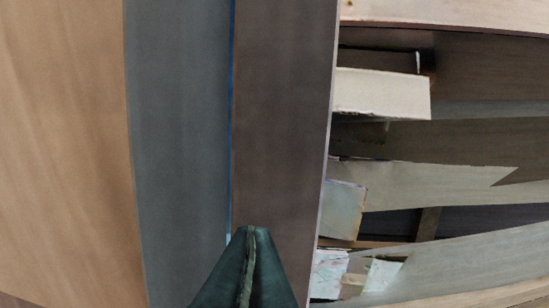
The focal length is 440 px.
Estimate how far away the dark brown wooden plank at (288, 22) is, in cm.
12.3
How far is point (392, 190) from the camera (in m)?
1.066
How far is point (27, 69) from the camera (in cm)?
20.8
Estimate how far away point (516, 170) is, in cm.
113.6
